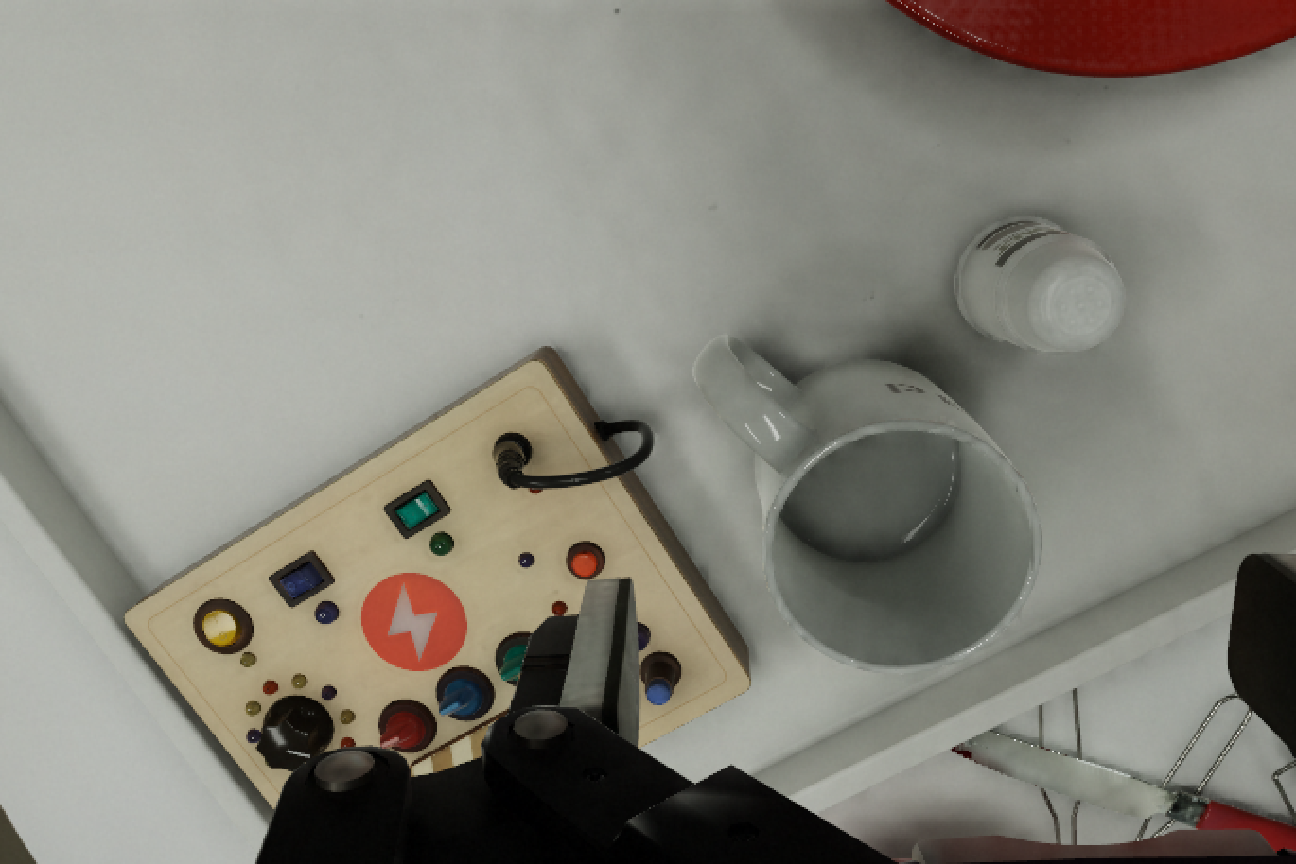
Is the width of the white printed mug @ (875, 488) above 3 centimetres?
yes
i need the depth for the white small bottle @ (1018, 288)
It's about 33.4 centimetres away.
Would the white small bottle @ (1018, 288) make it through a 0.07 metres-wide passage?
yes
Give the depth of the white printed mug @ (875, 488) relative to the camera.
Close to 40.8 centimetres.
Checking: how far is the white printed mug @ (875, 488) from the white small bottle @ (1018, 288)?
Looks like 10.3 centimetres.
